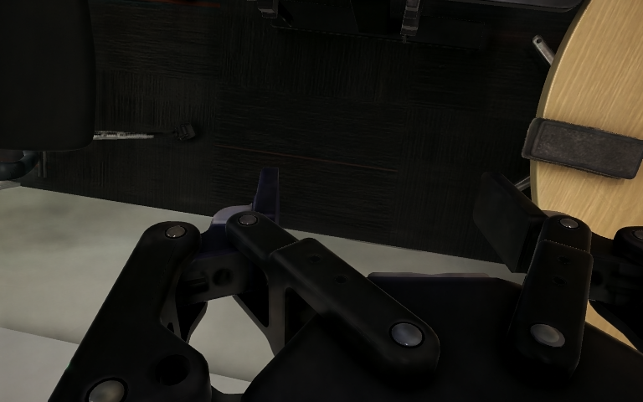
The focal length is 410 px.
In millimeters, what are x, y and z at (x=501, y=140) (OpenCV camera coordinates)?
(521, -176, 1179)

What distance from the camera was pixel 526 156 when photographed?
0.53m

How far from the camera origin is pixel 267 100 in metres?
1.27

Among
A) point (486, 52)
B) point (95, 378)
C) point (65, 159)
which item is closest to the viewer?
point (95, 378)

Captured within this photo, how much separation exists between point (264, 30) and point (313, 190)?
509mm

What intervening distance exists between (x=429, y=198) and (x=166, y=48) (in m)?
0.95

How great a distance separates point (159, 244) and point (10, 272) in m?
0.93

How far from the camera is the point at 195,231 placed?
10.6 cm

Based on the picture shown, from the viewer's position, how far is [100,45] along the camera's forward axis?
4.358ft

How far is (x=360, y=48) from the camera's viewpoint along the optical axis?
1194mm

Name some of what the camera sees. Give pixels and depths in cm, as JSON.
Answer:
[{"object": "dark grey eraser", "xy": [547, 140], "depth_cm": 50.0}]

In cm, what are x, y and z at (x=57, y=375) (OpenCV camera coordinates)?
(-32.2, 21.3, 49.6)

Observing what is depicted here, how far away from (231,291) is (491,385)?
0.230 ft

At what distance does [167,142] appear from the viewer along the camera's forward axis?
4.450 feet

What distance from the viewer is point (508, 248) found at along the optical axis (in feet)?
0.45

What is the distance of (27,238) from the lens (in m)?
1.00

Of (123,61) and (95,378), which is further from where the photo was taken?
(123,61)

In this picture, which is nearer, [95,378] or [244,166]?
[95,378]
